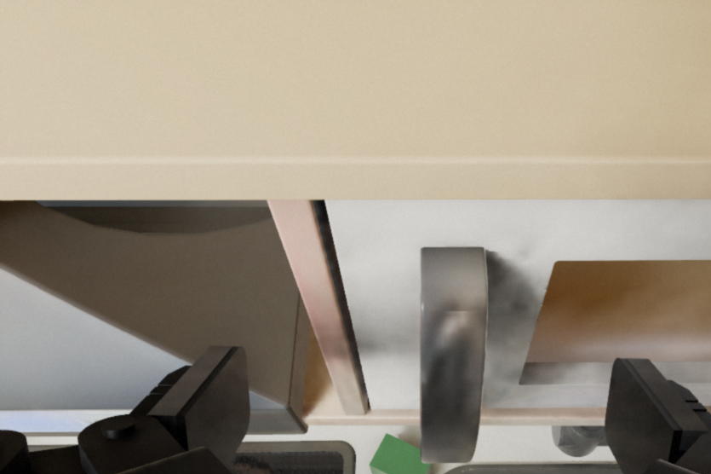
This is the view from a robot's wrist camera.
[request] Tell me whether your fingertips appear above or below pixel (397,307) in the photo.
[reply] Below.
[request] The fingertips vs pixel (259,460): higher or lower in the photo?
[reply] Higher.
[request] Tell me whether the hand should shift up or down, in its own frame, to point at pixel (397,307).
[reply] Up.
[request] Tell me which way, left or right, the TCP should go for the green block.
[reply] Left.
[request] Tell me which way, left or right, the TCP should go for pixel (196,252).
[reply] Left.
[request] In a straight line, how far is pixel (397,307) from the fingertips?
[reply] About 1.9 centimetres.
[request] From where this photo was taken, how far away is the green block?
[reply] About 44.5 centimetres.
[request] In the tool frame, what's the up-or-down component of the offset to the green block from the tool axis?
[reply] Down 17.9 centimetres.
